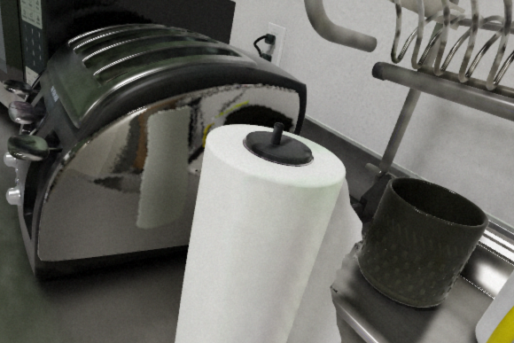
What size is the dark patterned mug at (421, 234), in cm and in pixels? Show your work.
Physical size ≈ 13.7 cm
Edge pixels: (390, 298), (446, 187)
Size in pixels = sqrt((446 - 390)^2 + (298 - 187)^2) = 124 px
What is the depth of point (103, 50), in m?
0.348
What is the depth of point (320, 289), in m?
0.264
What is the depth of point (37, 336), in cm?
26.5
